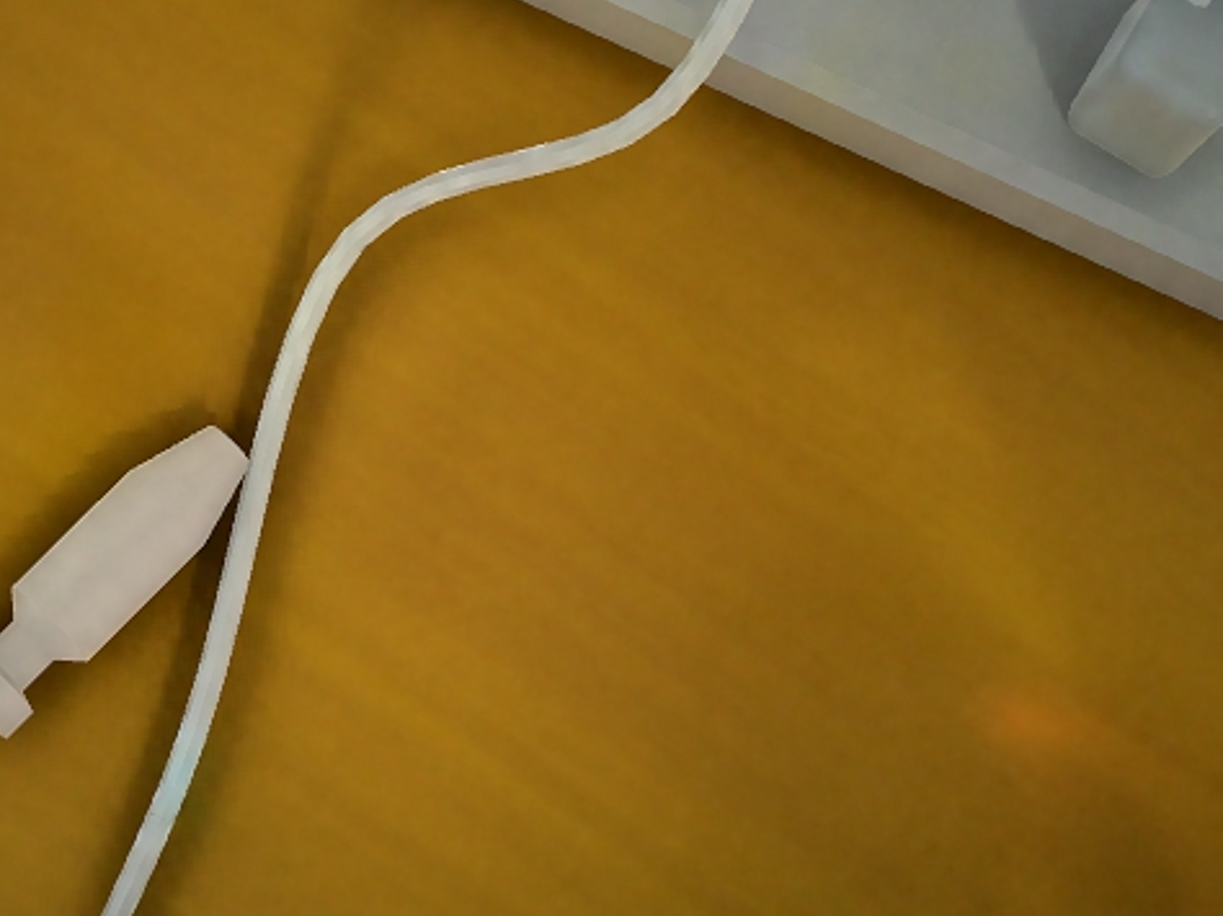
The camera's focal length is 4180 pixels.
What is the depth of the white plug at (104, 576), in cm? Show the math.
Actual size ≈ 1.9 cm
Opposite edges: (64, 536), (139, 611)
Apparent size = √((139 − 64)² + (611 − 536)²) = 106 px
Distance from the camera = focal length × actual size / apparent size = 4180 × 1.9 / 106 = 74.9 cm
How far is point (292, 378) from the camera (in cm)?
75.5
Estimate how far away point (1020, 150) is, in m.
0.759
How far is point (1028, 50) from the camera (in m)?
0.763
